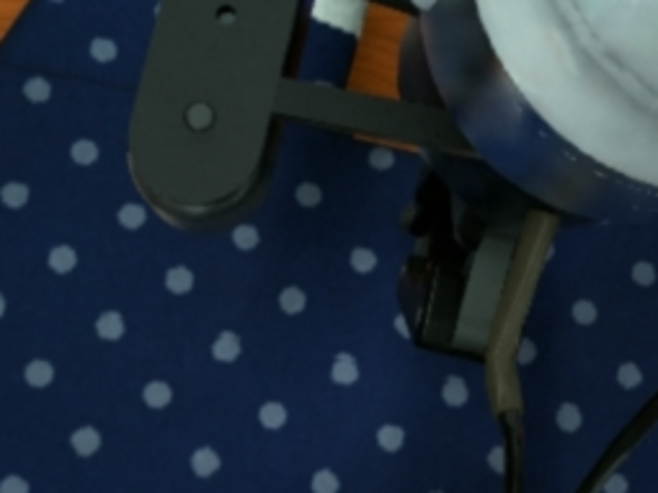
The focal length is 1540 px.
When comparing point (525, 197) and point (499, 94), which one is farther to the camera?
point (525, 197)

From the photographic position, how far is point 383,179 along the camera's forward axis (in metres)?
0.508

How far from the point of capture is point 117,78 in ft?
1.654

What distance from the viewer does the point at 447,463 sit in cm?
48.2

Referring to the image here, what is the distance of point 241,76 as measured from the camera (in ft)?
1.035

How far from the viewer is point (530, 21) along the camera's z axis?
0.250 m

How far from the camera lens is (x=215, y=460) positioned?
47.2 centimetres

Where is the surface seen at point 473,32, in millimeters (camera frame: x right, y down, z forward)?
(25, -38, 271)

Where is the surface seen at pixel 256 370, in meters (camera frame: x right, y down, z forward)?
(-0.022, 0.039, 0.482)

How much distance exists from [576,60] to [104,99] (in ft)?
0.922

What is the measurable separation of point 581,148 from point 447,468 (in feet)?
0.773

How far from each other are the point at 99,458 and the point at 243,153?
181 mm

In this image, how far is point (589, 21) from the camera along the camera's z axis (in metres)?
0.220

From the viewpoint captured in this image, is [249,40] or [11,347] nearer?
[249,40]

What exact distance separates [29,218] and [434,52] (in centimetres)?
21.9

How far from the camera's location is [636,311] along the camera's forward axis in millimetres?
507

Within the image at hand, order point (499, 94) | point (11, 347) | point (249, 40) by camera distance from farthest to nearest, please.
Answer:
point (11, 347) → point (249, 40) → point (499, 94)

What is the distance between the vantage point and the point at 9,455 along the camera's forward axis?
0.463 m

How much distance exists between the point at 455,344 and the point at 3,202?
0.542 ft

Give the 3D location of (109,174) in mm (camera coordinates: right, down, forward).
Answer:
(-69, -23, 494)

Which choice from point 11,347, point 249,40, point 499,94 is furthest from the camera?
point 11,347

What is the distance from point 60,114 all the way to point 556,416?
0.185m

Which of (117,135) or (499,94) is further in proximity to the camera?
(117,135)
